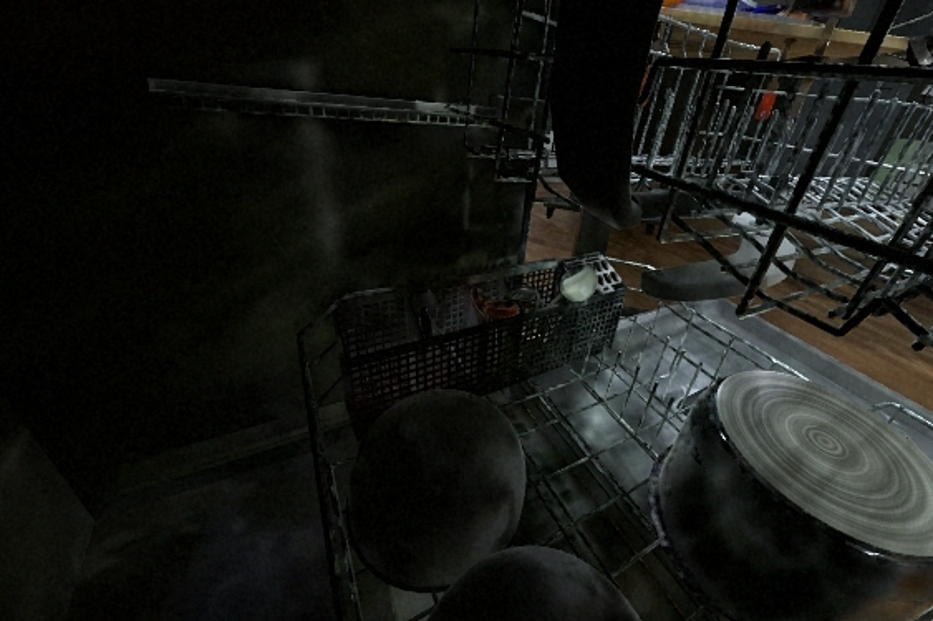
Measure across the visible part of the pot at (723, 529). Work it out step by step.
True size ≈ 25.4 cm
Edge pixels: (709, 611), (890, 425)
Size in pixels = √((890 - 709)² + (611 - 425)²) = 260 px
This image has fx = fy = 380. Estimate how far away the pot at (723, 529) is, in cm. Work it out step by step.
Depth = focal length · true size / size in pixels = 380 · 25.4 / 260 = 37.1 cm
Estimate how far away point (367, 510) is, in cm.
34.9
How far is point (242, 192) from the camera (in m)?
0.38
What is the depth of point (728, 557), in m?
0.34
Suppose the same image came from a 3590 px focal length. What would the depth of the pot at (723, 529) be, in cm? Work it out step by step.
Depth = focal length · true size / size in pixels = 3590 · 25.4 / 260 = 350.7 cm
